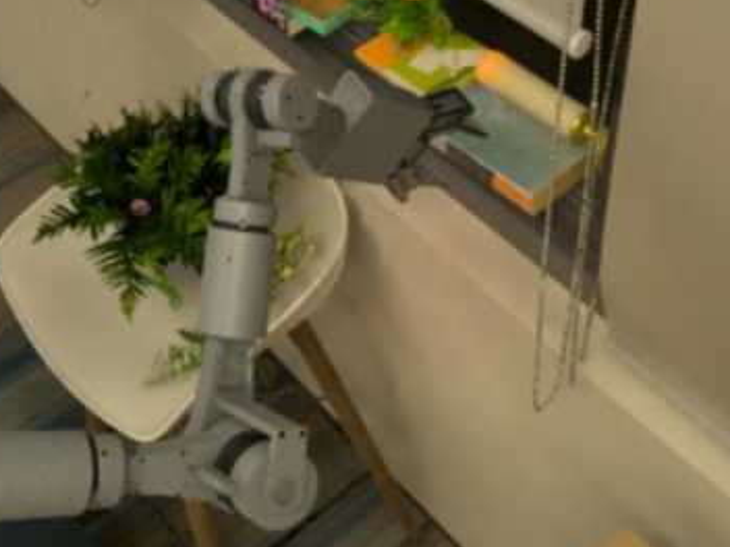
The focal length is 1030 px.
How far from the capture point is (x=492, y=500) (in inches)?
63.65

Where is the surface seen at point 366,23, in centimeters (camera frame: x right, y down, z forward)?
(0.2, -32.2, 132.6)

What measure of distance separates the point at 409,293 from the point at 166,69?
0.605 m

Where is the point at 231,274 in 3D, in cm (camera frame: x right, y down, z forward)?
(-10.5, 0.1, 80.9)

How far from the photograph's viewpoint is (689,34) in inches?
27.48

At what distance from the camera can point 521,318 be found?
3.837 feet

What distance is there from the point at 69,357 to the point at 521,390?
0.582 metres

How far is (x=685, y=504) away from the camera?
3.607 feet

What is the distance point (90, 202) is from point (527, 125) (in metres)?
0.536

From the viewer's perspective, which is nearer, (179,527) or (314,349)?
(314,349)

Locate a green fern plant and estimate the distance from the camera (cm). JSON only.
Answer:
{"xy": [181, 160], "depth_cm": 124.1}

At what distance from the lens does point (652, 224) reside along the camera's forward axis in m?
0.855

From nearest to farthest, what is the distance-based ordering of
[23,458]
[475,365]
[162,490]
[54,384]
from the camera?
[23,458] → [162,490] → [475,365] → [54,384]

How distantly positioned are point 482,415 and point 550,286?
31.2 cm

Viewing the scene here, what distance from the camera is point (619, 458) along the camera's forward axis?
1.167 meters

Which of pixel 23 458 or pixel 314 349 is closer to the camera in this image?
pixel 23 458

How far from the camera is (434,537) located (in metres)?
1.935

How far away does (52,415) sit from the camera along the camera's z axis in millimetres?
2174
